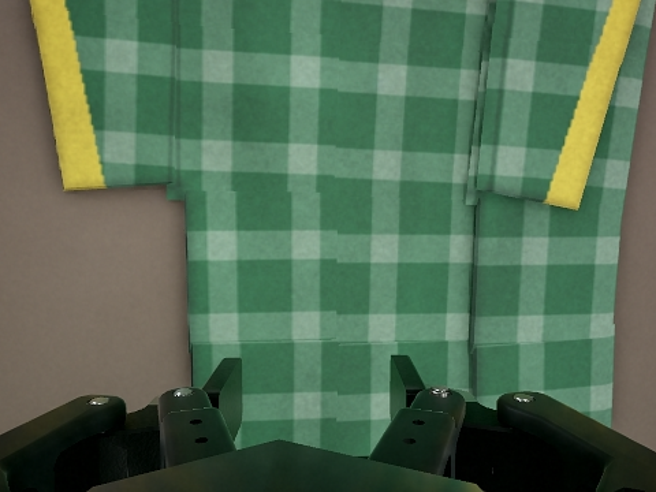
Getting the fingertips onto the spot at <494, 78> requires moving 3.2 inches right, 4.7 inches up and 3.3 inches forward.
